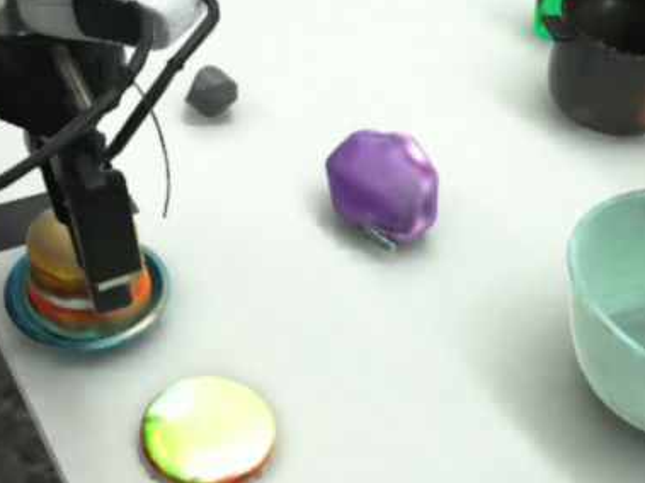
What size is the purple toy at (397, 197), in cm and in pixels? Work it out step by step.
Real size ≈ 8.1 cm
Edges: (342, 142), (428, 228)
Size in pixels = √((428 - 342)² + (228 - 142)²) = 122 px
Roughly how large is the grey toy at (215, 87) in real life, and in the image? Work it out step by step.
Real size ≈ 3.6 cm
Edges: (197, 112), (226, 73)
Size in pixels = √((226 - 197)² + (112 - 73)²) = 49 px
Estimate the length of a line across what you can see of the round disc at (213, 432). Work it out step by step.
Real size ≈ 7.1 cm
Edges: (139, 432), (275, 432)
Size in pixels = 275 - 139 = 136 px
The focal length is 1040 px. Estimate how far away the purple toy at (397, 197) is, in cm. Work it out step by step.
Depth = focal length · real size / size in pixels = 1040 · 8.1 / 122 = 69.0 cm
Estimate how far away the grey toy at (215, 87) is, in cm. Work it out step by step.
Depth = focal length · real size / size in pixels = 1040 · 3.6 / 49 = 76.4 cm
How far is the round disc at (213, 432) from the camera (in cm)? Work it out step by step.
Depth = focal length · real size / size in pixels = 1040 · 7.1 / 136 = 54.3 cm
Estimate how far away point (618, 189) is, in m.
0.764
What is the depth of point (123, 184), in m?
0.490
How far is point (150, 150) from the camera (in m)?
0.746
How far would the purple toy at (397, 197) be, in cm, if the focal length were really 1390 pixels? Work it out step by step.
Depth = focal length · real size / size in pixels = 1390 · 8.1 / 122 = 92.3 cm
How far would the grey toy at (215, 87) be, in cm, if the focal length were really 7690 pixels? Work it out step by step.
Depth = focal length · real size / size in pixels = 7690 · 3.6 / 49 = 565.0 cm
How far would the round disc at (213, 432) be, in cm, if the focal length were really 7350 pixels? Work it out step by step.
Depth = focal length · real size / size in pixels = 7350 · 7.1 / 136 = 383.7 cm
